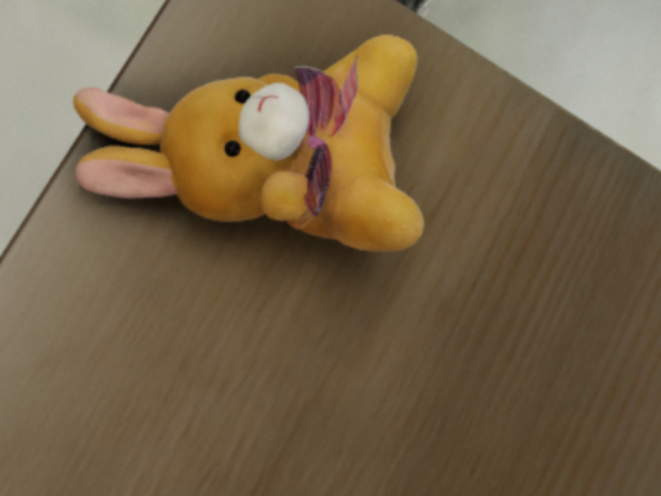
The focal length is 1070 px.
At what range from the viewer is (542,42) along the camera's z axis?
117.1cm

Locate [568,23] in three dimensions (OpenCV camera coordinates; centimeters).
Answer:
(26.3, -24.9, 118.7)

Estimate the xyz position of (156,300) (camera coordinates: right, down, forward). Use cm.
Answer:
(-4.3, 1.3, 26.3)

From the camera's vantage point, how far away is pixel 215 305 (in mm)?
267

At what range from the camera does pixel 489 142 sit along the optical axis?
0.984 feet

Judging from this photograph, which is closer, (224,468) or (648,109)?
(224,468)

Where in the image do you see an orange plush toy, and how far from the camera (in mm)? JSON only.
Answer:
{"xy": [305, 146], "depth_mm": 254}

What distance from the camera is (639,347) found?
0.300m

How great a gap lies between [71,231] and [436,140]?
0.102m

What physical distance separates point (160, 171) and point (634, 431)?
0.482 ft

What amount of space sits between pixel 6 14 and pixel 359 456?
32.95 inches

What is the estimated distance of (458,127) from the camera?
298mm

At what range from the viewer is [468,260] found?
29.0cm

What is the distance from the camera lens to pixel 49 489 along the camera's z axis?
0.810ft

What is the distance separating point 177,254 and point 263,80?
49mm

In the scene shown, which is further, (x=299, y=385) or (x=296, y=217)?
(x=299, y=385)

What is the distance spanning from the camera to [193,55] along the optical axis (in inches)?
11.01
